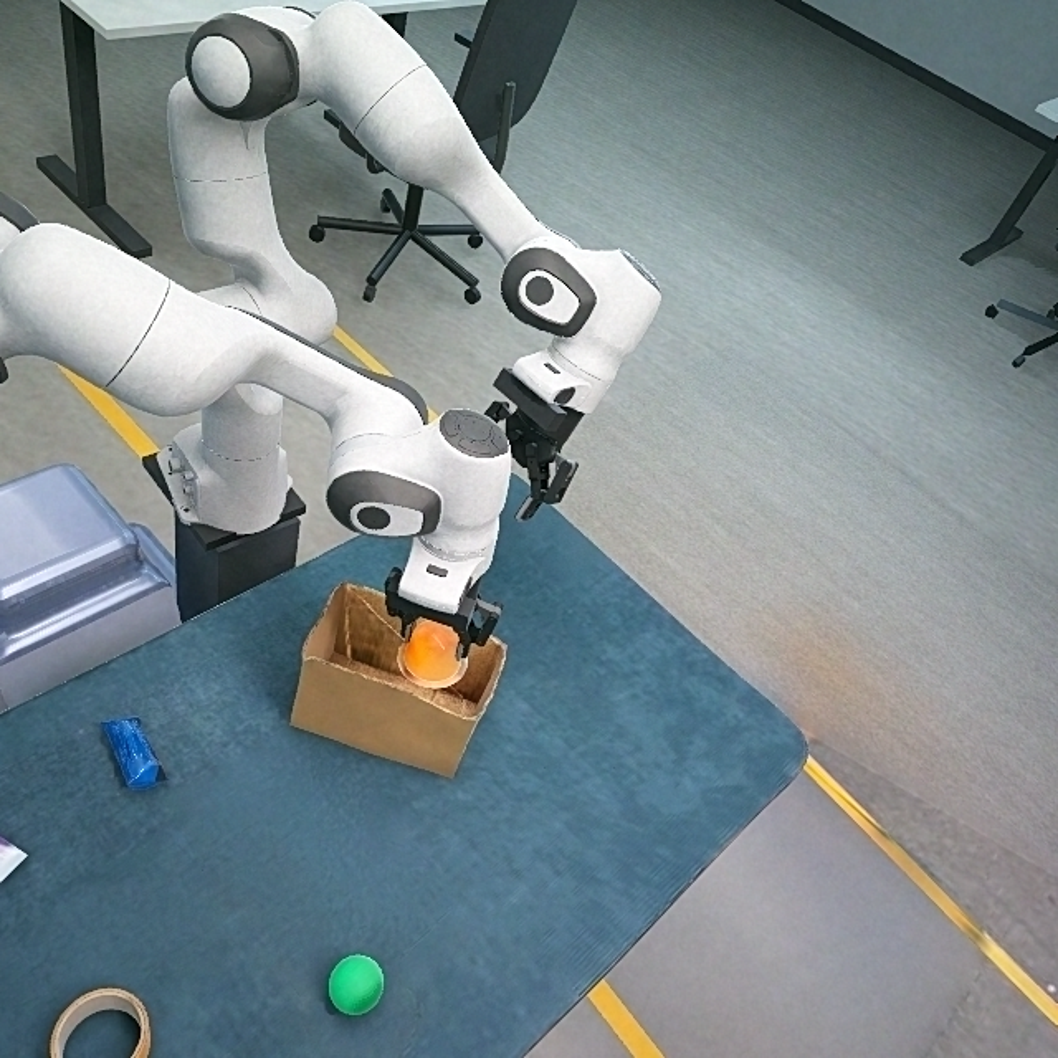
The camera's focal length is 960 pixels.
In camera coordinates, the green ball has a depth of 1029 millimeters.
The breadth of the green ball is about 57 millimeters.
